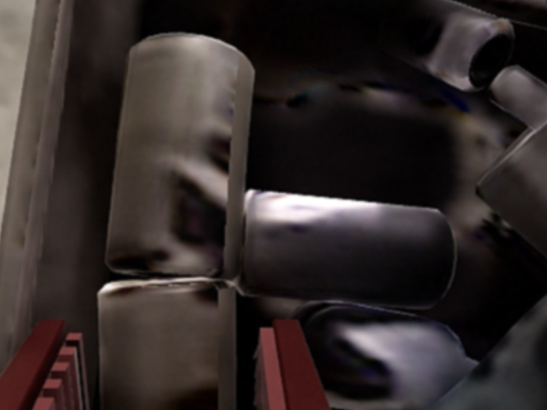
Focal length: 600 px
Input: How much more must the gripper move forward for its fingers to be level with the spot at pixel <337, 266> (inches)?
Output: 0.3 inches more.
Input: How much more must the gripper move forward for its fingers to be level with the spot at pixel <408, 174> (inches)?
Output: 1.6 inches more.
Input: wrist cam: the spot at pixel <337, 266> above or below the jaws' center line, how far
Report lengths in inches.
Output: Looks like 0.7 inches up.
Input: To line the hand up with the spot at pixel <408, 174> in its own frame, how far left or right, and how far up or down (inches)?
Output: It's 1.8 inches right and 0.9 inches up.
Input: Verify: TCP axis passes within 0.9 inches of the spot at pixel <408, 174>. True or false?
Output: False
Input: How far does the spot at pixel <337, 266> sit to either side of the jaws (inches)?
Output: Roughly 1.0 inches right.
